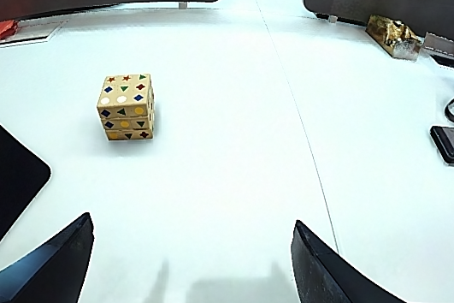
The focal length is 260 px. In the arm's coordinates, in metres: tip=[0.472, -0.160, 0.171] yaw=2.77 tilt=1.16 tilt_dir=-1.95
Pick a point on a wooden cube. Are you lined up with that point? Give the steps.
Wooden cube: pixel (126, 114)
Where the gripper would land if it went straight down: (196, 281)
Offset right in the image ≈ -0.081 m
Offset up in the image ≈ 0.158 m
Image right, in the arm's axes = (cos(yaw), sin(yaw)) = (cos(2.77), sin(2.77)) = (-0.932, 0.363)
Image up, in the arm's axes = (-sin(yaw), cos(yaw)) = (-0.363, -0.932)
Move = offset right · image right + offset up · image up = -0.081 · (-0.932, 0.363) + 0.158 · (-0.363, -0.932) = (0.018, -0.177) m
Goal = tip + move = (0.472, -0.160) + (0.018, -0.177) = (0.490, -0.337) m
Distance to move = √(0.018² + (-0.177)²) = 0.178 m
Lined up (within 0.02 m)? 0.178 ≥ 0.02, so no
